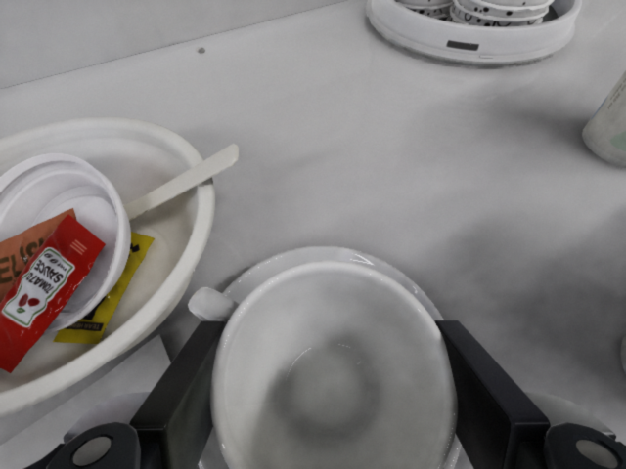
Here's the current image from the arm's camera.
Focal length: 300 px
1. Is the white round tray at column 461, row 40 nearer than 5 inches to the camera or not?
No.
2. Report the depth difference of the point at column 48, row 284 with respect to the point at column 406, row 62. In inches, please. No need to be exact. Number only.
-7
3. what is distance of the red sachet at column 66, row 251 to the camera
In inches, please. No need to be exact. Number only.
6
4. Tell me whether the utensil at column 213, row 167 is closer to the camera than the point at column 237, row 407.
No.
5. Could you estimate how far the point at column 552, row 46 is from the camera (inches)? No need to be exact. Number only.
12
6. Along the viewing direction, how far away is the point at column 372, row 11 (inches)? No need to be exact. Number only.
14
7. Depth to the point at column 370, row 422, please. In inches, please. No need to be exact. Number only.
4
